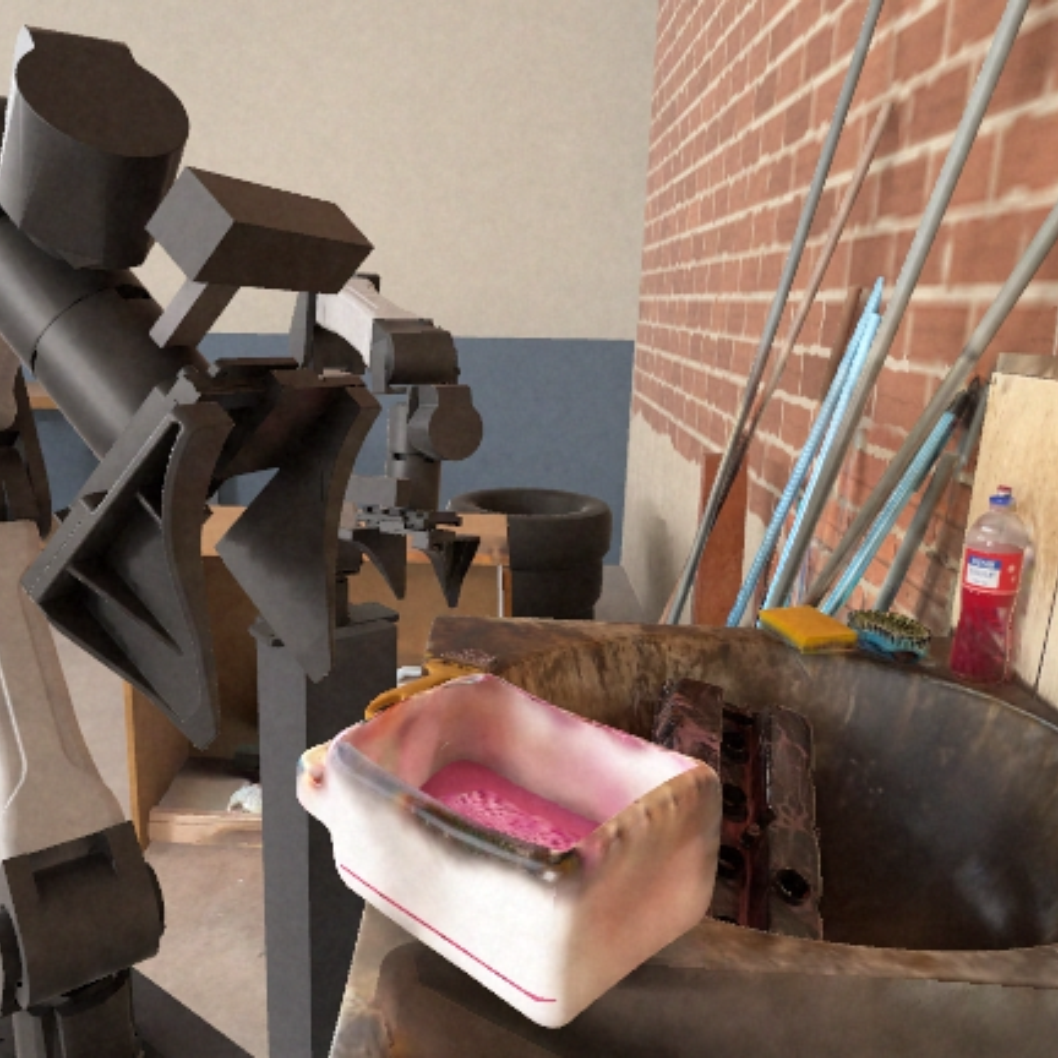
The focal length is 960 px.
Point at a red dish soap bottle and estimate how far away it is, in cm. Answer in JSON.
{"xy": [971, 642], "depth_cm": 110.1}
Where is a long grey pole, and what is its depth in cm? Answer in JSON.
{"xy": [706, 520], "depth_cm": 169.4}
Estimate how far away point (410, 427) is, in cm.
91.5
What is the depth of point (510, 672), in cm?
113.8
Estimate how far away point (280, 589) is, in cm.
41.5
